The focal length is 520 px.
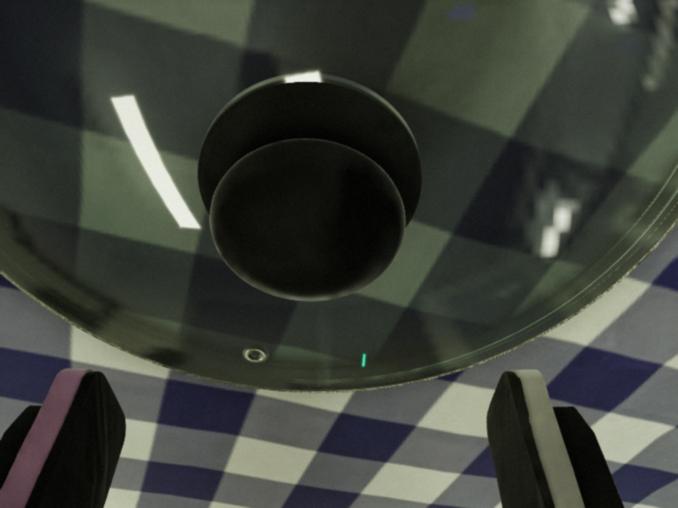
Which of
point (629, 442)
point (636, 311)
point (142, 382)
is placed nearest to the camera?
point (636, 311)

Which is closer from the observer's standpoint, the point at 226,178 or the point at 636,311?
the point at 226,178

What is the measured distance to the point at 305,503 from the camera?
33.5 centimetres

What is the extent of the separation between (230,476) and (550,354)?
0.644ft

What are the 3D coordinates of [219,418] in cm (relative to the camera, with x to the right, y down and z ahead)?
(-6.2, 8.5, 27.1)

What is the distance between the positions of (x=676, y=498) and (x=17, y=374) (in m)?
0.390

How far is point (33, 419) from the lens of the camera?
0.301ft

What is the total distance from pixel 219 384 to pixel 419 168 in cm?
16.4

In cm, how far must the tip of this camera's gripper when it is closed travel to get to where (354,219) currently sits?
3.1

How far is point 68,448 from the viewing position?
0.280 feet

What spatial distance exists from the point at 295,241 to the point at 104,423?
51 mm

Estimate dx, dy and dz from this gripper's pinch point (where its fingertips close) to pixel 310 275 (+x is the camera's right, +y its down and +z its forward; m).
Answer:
(0.000, -0.016, 0.011)

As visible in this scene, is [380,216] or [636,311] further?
[636,311]

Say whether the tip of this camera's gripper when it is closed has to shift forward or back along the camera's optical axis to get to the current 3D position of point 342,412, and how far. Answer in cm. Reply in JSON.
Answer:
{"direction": "forward", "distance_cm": 15.7}

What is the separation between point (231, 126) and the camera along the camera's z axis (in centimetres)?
12.6

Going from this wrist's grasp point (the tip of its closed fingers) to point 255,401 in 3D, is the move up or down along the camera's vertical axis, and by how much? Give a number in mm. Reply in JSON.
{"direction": "down", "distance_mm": 52}

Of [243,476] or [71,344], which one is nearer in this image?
[71,344]

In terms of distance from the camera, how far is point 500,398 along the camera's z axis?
0.324ft

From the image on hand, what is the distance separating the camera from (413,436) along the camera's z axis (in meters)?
0.283

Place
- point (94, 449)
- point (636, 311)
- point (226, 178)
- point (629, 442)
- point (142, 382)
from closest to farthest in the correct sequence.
1. point (94, 449)
2. point (226, 178)
3. point (636, 311)
4. point (142, 382)
5. point (629, 442)

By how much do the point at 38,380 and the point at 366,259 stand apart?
20.3 cm

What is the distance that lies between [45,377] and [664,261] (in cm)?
27.2

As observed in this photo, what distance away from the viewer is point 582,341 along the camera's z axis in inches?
9.16

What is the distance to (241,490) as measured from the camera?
0.324m

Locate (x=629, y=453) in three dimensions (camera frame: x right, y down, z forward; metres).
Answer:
(0.164, 0.113, 0.297)

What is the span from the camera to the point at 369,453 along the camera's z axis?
295mm

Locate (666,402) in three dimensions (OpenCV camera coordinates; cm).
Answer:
(16.5, 7.5, 26.4)
